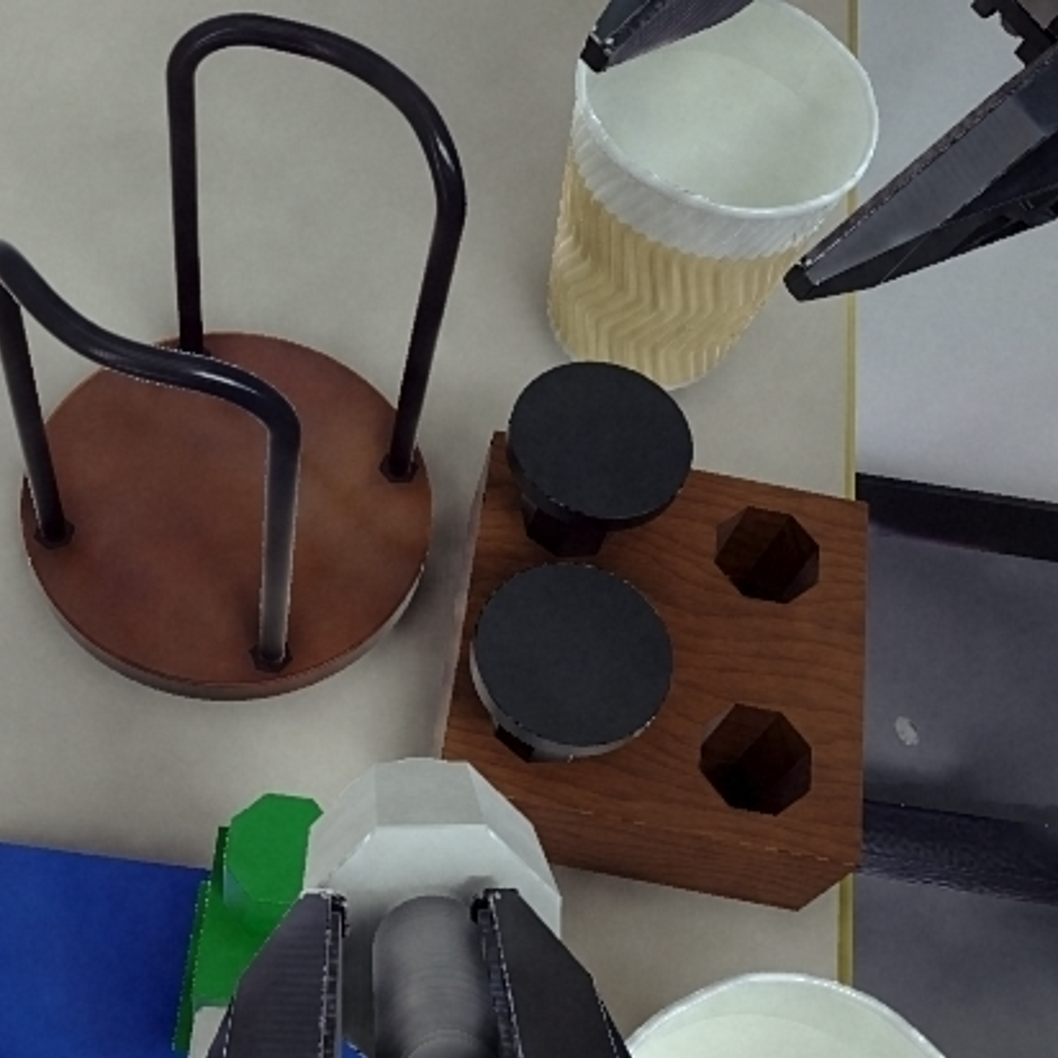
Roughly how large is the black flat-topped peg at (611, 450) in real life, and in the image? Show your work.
Physical size: about 4.0 cm
Edge pixels: (513, 476), (690, 430)
Size in the image = sqrt((690 - 513)^2 + (476 - 430)^2) = 183 px
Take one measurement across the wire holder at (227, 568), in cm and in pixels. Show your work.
Physical size: about 15.1 cm
Edge pixels: (170, 693), (247, 13)
Size in the image = sqrt((247 - 170)^2 + (693 - 13)^2) = 684 px
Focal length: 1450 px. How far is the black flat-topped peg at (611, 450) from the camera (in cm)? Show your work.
Distance = focal length * physical size / size in the image = 1450 * 4.0 / 183 = 31.7 cm
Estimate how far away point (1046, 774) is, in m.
1.223
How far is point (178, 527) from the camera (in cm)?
36.2
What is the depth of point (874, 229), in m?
0.169
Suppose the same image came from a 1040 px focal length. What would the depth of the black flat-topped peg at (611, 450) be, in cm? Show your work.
Distance = focal length * physical size / size in the image = 1040 * 4.0 / 183 = 22.7 cm
